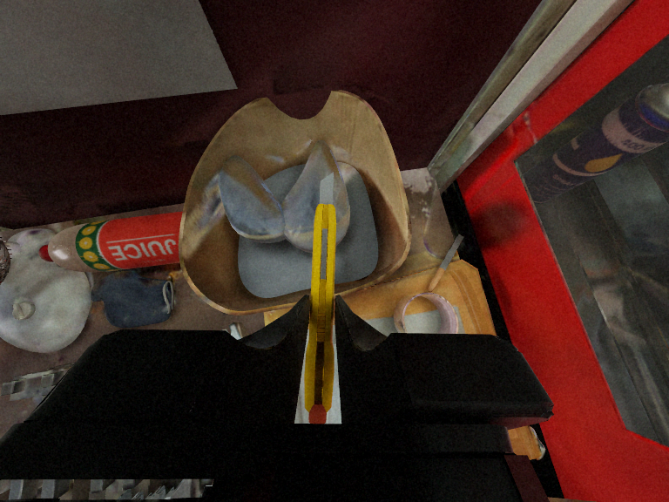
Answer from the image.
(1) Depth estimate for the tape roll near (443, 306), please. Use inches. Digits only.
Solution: 13.8
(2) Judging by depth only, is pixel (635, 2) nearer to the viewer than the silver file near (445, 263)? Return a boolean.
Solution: true
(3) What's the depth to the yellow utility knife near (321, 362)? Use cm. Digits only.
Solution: 14.3
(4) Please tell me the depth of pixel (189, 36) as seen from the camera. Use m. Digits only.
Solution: 0.190
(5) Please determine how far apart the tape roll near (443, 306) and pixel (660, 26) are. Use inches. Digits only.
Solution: 13.5
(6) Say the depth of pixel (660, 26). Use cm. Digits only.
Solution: 17.7
